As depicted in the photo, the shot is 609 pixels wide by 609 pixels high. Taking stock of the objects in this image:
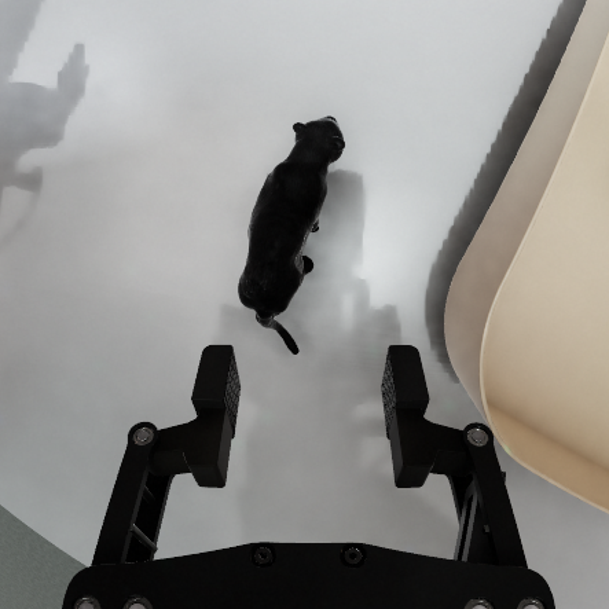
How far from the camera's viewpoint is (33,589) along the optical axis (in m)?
1.18

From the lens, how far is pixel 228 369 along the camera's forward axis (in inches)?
4.20

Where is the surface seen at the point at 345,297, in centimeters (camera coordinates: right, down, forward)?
(2.0, -0.3, 21.4)

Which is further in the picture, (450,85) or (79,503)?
(79,503)

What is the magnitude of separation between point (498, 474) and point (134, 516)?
0.08 m

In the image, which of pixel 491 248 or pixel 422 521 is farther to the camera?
pixel 422 521

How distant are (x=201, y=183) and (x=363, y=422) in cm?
15.0

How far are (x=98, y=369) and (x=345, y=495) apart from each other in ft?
0.52

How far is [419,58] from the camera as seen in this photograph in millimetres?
194

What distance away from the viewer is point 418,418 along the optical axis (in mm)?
98

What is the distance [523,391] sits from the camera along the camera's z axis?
0.21 metres

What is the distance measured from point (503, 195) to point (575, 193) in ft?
0.21

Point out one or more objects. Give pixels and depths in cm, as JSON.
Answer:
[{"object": "black panther toy", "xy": [299, 182], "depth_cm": 16.2}]

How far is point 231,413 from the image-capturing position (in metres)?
0.11

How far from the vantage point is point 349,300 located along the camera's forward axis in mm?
215

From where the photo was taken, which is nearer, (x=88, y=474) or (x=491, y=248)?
(x=491, y=248)

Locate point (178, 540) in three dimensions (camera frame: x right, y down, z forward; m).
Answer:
(-0.082, 0.152, 0.243)

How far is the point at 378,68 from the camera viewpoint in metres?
0.20
